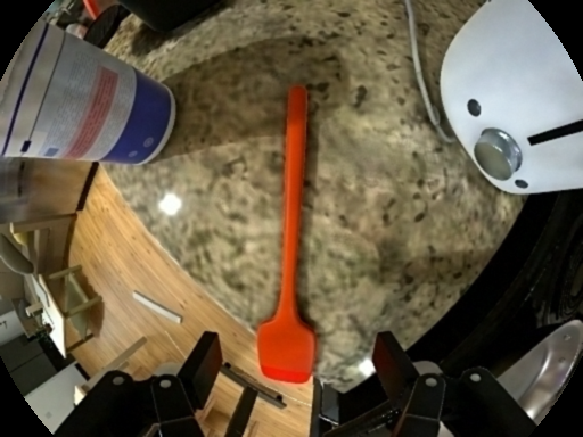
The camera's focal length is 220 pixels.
Hey, is the hand aimed at the red utensil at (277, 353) to within about 0.045 meters? Reply YES or NO.

NO

Robot, is pixel (153, 102) under 0.5 meters from your finger tips? Reply YES or NO.

YES

How far vertically does pixel (261, 122) sit from the gripper's forward line, in the gripper's own frame (m)?

up by 0.153 meters

Side offset from my fingertips to pixel (458, 332) (m)?

right by 0.175 meters

How far away along the pointing direction is the red utensil from the gripper fingertips (m)?

0.102 meters

